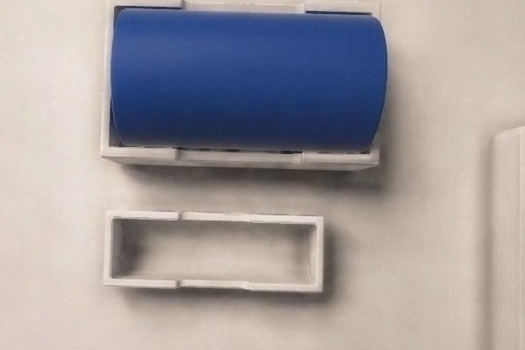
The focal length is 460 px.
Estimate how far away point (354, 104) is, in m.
0.099
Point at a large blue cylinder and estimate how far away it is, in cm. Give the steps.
Position in the image: (239, 73)
Endpoints: (110, 76), (387, 84)
Apparent size = √((387 - 110)² + (84 - 76)²) = 277 px
Real size ≈ 5.8 cm
Distance = focal length × real size / apparent size = 460 × 5.8 / 277 = 9.6 cm
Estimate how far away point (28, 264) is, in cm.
12.8
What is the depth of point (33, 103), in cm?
13.0
